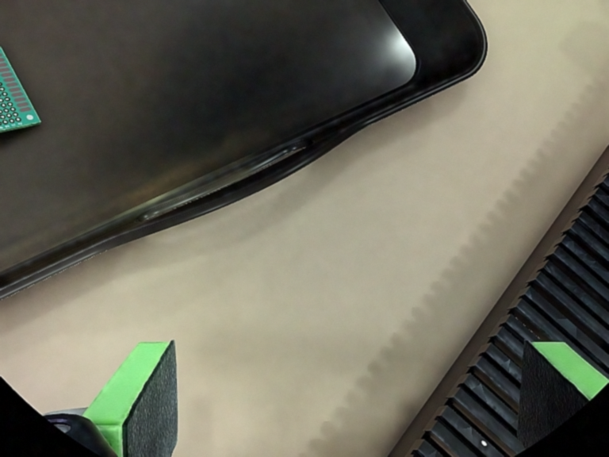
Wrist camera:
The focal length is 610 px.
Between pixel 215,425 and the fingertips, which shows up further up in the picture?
the fingertips
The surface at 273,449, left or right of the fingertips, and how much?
21 mm to the left
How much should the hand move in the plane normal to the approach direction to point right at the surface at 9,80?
131 mm to the left, 75 mm up
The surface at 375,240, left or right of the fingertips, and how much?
23 mm to the right
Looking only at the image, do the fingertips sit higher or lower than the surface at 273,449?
higher
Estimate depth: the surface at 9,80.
251 mm
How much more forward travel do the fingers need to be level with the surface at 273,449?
88 mm
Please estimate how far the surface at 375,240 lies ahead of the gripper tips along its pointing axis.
138 mm
